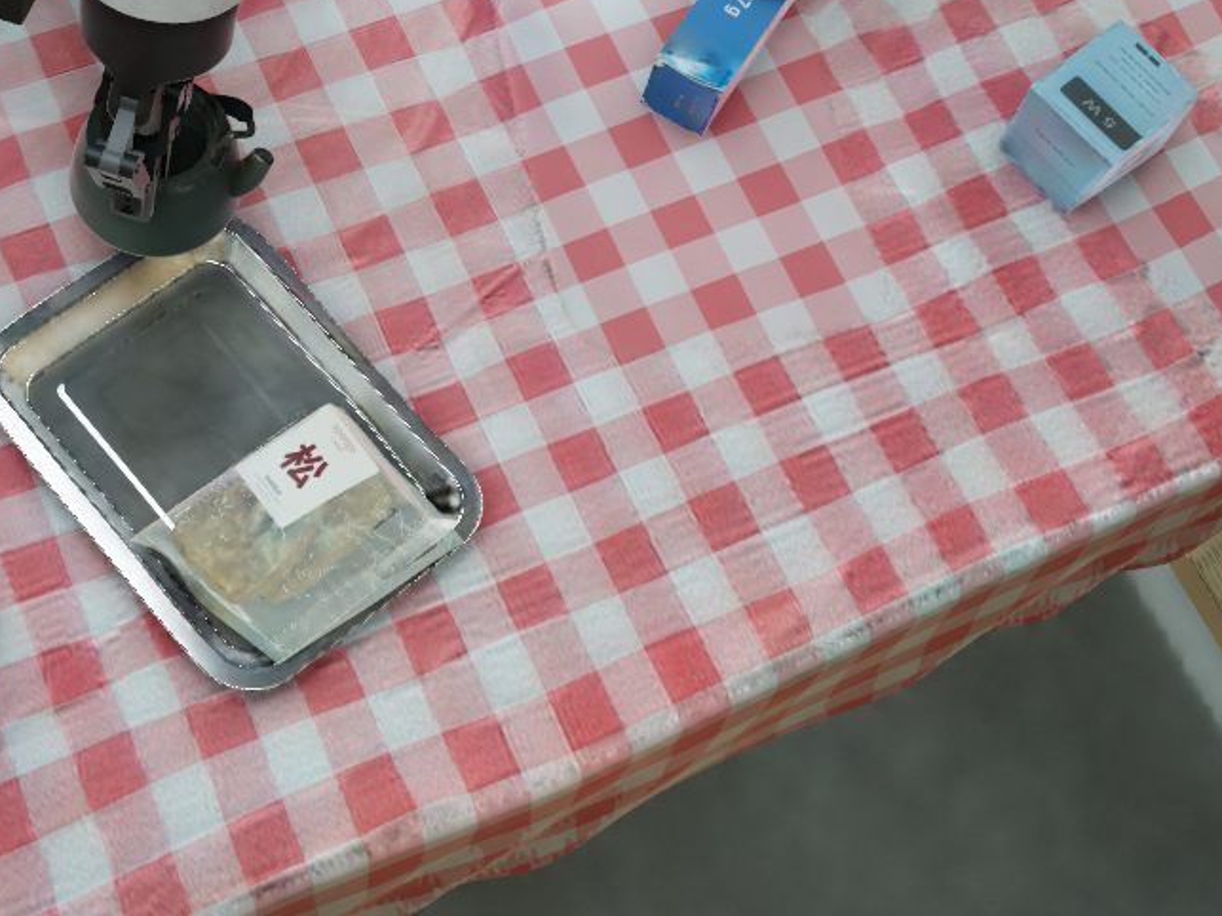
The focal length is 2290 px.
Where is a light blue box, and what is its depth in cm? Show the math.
Pixel: (1127, 88)
Edges: (1032, 181), (1159, 54)
Size in pixels = sqrt((1159 - 1032)^2 + (181 - 54)^2) = 180 px
True size: about 10.7 cm
Depth = focal length * true size / size in pixels = 2290 * 10.7 / 180 = 136.1 cm
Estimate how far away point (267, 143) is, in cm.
135.3
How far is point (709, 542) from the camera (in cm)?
128.2
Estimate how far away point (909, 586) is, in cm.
128.8
